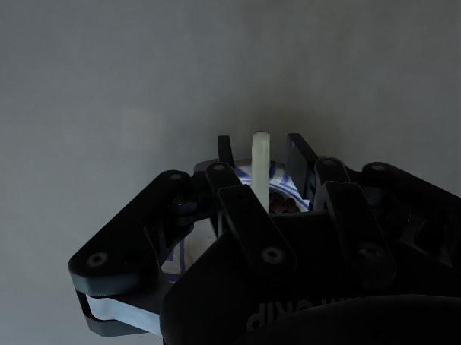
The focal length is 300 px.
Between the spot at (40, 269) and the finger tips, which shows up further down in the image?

The spot at (40, 269)

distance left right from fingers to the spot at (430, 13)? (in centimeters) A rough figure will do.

13 cm right

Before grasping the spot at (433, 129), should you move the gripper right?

Yep

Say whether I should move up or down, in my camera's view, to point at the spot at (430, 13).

Up

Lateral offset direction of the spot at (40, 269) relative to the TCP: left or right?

Left

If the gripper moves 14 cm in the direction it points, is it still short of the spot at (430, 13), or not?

Nope

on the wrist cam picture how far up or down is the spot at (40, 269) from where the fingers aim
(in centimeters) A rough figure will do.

12 cm down

